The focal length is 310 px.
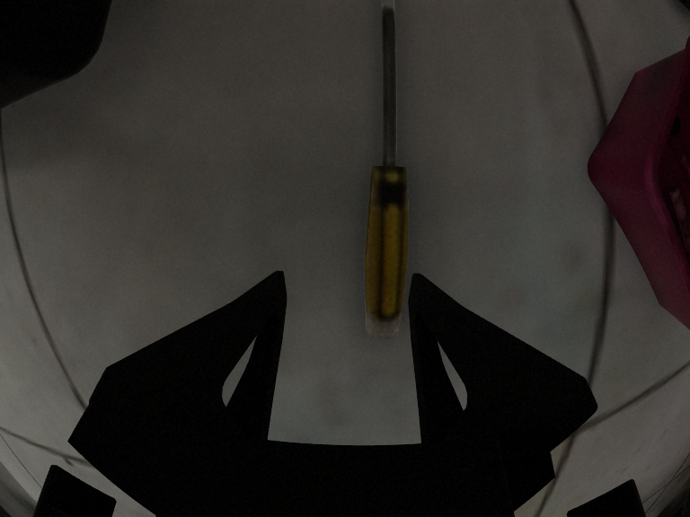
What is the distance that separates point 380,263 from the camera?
0.141 m

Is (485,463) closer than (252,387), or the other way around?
(485,463)

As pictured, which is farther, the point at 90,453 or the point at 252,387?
the point at 252,387

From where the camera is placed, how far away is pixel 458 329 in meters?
0.067

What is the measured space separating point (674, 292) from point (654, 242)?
0.180 feet

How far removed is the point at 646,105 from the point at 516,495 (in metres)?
0.198

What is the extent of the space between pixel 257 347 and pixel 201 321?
3.5cm

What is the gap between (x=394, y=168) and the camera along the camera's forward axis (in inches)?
5.18

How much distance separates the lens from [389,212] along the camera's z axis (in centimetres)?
13.5

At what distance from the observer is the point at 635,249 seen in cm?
15.2

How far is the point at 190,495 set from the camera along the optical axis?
0.031m

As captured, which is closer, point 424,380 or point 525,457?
point 525,457

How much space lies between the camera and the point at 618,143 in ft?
0.387

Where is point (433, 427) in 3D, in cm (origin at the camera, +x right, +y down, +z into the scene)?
(2.7, 5.3, 8.5)

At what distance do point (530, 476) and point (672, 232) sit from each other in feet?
0.466

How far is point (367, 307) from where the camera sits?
0.501 ft

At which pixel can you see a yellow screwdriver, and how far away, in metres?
(387,222), 0.136 metres

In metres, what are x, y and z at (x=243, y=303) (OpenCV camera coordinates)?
(-0.027, 0.012, 0.081)
